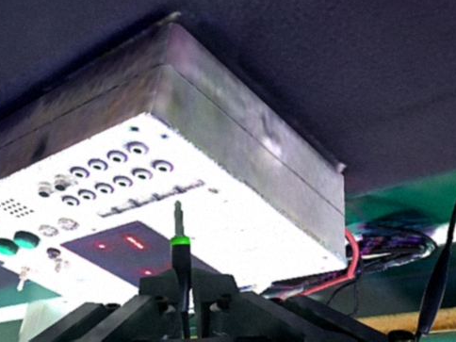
- Shift the hand to face the black headset cable at (432, 285): how much over and up or down? Write numbers in words.
- right: eleven centimetres, down: one centimetre
- Give me the range from the camera to the black headset cable at (432, 285). Write numbers in words.
- twenty-six centimetres
